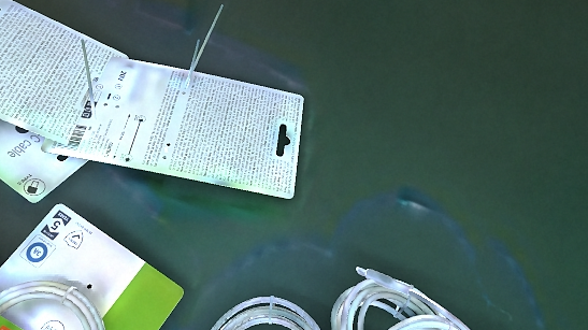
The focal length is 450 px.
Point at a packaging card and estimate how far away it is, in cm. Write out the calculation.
Position in the image: (146, 111)
Edge pixels: (80, 104), (298, 145)
Apparent span = sqrt((298 - 80)^2 + (145 - 104)^2) = 222 px
True span: about 16.6 cm
Depth = focal length * true span / apparent span = 450 * 16.6 / 222 = 33.6 cm
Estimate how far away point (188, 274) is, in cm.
29.8
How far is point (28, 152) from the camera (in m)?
0.31
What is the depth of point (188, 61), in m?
0.40
